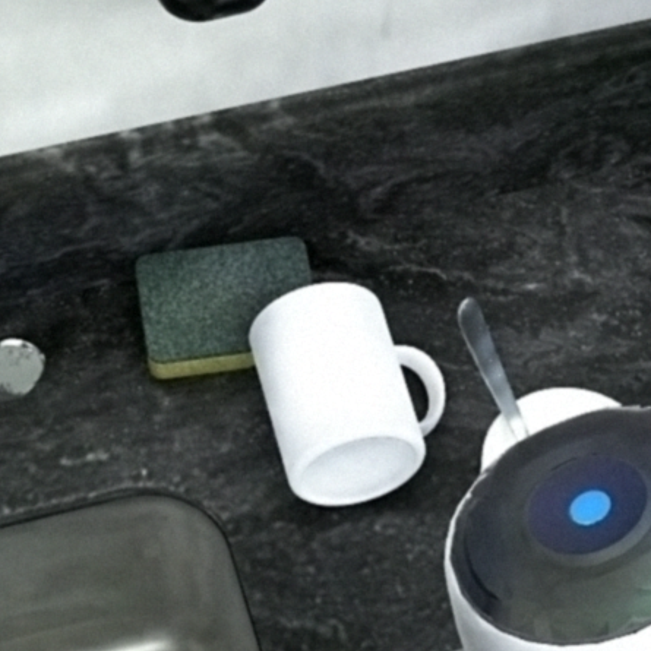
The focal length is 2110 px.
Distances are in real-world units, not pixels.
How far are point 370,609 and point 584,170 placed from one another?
0.952 ft

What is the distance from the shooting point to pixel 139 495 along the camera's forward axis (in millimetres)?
1039

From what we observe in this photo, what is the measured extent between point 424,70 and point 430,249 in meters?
0.11

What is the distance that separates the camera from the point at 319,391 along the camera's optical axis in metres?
0.99

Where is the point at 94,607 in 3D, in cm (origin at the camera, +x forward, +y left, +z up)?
(111.3, 12.2, -14.9)

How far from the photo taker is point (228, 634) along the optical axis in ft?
3.56

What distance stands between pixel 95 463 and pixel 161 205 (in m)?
0.13

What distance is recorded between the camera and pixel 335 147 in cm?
107.1

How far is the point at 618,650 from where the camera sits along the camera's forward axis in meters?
0.46

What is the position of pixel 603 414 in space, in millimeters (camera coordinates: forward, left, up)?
(499, -66, -21)

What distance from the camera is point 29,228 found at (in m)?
1.05

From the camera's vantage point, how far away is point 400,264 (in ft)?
3.67

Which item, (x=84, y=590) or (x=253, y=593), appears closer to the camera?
(x=253, y=593)

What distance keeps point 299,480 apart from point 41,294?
0.626 feet

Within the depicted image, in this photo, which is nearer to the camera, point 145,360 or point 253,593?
point 253,593

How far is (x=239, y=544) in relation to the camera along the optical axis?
102.2 centimetres
